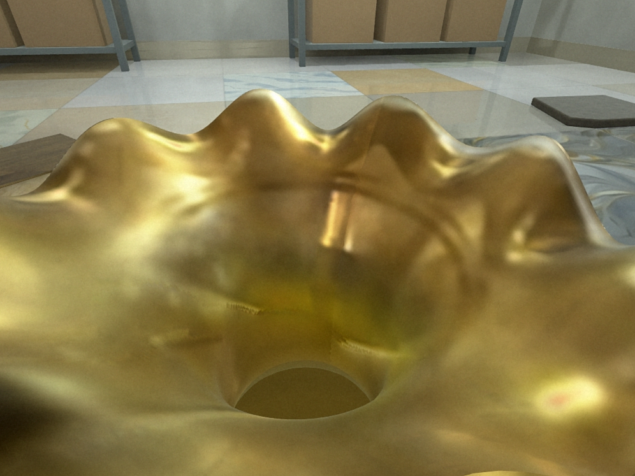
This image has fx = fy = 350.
### Answer this for the image: the surface at (292, 120) closer to the camera than the surface at (107, 156)? Write 1 for yes and 0 for no.
0

### Tell me if the surface at (302, 261) is beyond 6.8 cm from the camera. Write 1 for yes and 0 for no.
1

### the surface at (361, 392) further than 10 cm from cam
Write 1 for yes and 0 for no.
1

### How far away does the surface at (548, 257) sit from the point where this was shot, in cm?
Around 6.3 cm.

